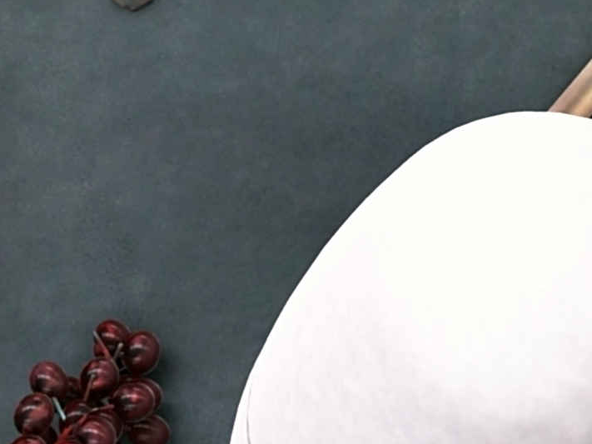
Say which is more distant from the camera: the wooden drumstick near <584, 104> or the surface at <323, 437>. I think the wooden drumstick near <584, 104>.
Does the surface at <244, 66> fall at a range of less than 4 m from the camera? yes
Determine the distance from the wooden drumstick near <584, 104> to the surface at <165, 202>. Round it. Just about 0.2 m.
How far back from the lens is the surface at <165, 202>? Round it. Somewhere near 1.8 m.
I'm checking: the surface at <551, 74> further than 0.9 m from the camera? yes
